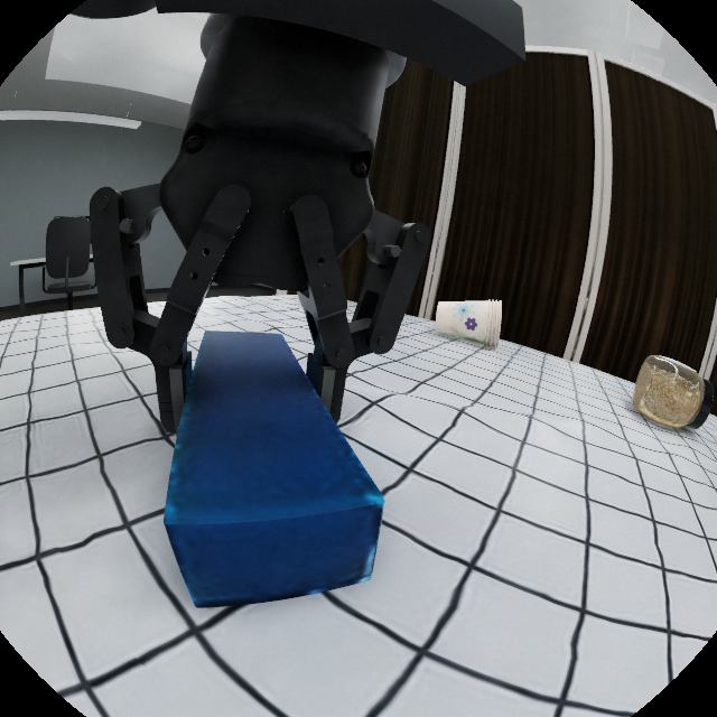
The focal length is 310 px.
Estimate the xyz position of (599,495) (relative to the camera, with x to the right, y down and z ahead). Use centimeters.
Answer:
(13.3, 7.6, 12.3)

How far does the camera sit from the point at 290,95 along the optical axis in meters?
0.064

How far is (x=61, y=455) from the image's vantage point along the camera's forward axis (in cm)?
9.1

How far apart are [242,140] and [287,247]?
4.3 centimetres

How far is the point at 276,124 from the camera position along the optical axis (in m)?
0.072

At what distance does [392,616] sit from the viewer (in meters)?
0.068

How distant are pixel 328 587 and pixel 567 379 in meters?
0.396

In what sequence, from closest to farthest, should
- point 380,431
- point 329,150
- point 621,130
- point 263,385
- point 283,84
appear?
point 283,84
point 329,150
point 263,385
point 380,431
point 621,130

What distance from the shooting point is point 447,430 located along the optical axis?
18.0cm

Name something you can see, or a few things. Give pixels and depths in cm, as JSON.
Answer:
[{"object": "dark blue box", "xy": [243, 534], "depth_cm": 5.8}, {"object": "clear jar", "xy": [667, 382], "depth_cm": 21.1}, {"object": "white paper cups", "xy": [465, 324], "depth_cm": 43.4}]

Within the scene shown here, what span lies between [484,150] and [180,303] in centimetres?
104.5

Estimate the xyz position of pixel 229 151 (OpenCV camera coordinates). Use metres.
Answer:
(-0.045, -0.071, 0.084)

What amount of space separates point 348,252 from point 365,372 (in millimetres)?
767

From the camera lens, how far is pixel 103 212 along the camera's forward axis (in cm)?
7.3

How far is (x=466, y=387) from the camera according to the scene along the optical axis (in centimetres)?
26.3

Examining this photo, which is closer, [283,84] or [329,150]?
[283,84]

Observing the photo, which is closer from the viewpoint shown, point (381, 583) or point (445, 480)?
point (381, 583)

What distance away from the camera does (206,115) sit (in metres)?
0.066
